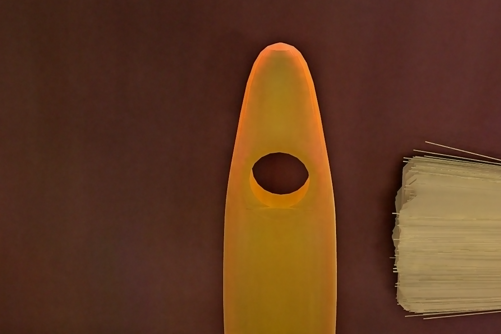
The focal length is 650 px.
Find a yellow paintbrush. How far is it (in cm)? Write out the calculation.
Pixel: (292, 243)
Edge pixels: (227, 188), (332, 188)
Apparent size = 332 - 227 = 105 px
Real size ≈ 1.4 cm
Distance from the camera = focal length * real size / apparent size = 650 * 1.4 / 105 = 8.7 cm
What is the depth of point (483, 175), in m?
0.106
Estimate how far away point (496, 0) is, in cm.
10.1
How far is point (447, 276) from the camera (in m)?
0.108
